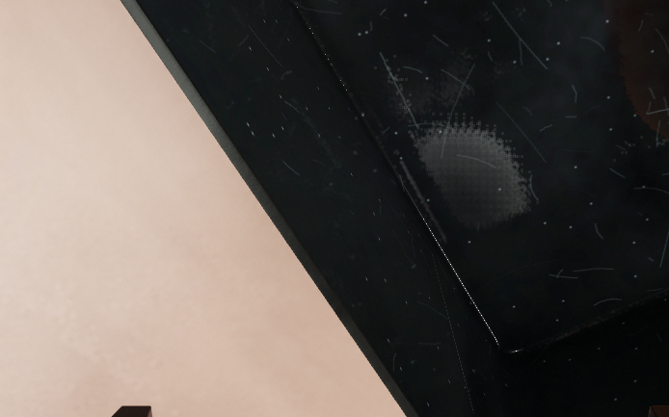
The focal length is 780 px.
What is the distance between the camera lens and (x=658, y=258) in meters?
0.249

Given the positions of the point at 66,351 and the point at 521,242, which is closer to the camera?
the point at 521,242

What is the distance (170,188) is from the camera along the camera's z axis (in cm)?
24.8

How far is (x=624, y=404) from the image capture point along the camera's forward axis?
9.03 inches

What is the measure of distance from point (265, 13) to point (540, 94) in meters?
0.087

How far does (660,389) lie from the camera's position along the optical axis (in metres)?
0.227

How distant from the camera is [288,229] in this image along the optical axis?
14.0 cm

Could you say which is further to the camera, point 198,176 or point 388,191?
point 198,176

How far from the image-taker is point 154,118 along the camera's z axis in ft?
0.779

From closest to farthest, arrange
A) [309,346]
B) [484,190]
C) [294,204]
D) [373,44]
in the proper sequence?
[294,204]
[373,44]
[484,190]
[309,346]

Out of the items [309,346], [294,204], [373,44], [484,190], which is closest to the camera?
[294,204]

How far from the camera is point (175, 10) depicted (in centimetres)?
13.5

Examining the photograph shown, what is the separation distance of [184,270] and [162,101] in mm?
59

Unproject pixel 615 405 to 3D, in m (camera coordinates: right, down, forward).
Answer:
(0.083, 0.059, 0.231)

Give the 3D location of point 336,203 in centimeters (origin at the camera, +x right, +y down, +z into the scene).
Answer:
(0.1, -0.1, 17.2)

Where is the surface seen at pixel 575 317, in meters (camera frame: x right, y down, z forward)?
(0.081, 0.037, 0.261)

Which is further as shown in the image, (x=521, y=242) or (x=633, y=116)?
(x=521, y=242)

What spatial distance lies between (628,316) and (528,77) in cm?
9.0

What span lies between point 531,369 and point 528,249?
4.2 centimetres

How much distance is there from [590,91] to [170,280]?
148 millimetres

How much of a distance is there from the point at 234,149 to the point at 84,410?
0.195 meters

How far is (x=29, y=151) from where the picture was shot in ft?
0.800

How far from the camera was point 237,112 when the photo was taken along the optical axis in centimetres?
14.1
